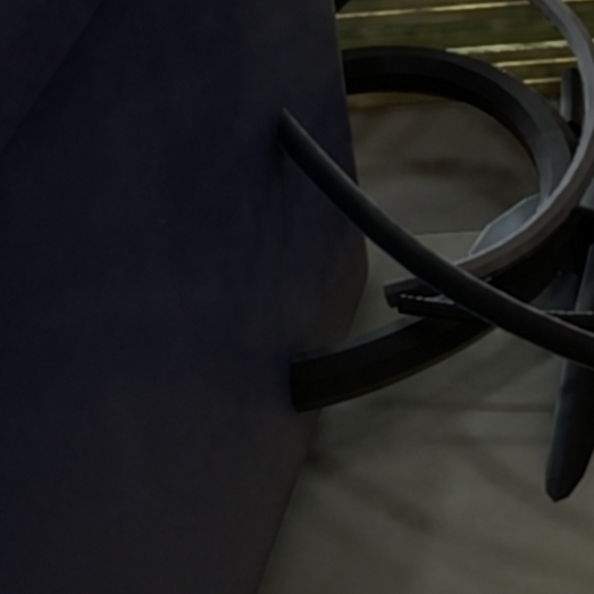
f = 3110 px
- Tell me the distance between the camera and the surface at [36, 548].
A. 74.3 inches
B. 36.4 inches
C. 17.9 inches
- C. 17.9 inches
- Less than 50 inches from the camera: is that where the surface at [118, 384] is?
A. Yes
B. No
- A. Yes
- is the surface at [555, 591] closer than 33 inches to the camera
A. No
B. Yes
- B. Yes
